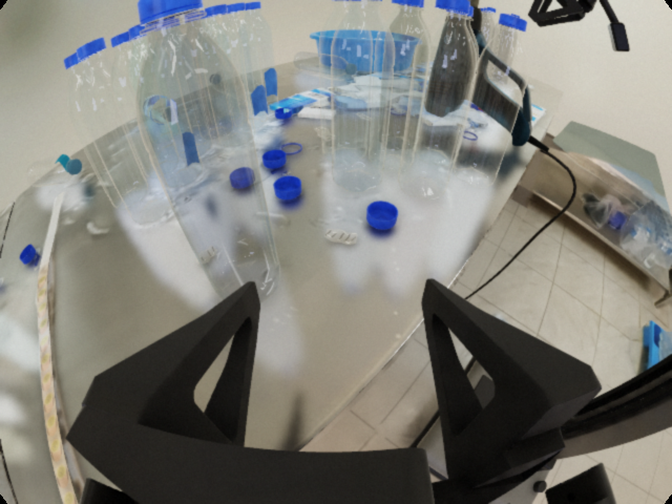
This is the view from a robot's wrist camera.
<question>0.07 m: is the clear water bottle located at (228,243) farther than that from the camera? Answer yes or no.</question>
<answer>Yes</answer>
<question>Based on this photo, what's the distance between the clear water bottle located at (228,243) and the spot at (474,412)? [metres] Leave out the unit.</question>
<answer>0.143</answer>
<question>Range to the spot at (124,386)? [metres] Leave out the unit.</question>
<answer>0.043</answer>
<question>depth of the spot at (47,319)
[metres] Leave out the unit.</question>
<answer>0.178</answer>
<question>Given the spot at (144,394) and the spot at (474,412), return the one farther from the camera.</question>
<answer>spot at (474,412)</answer>
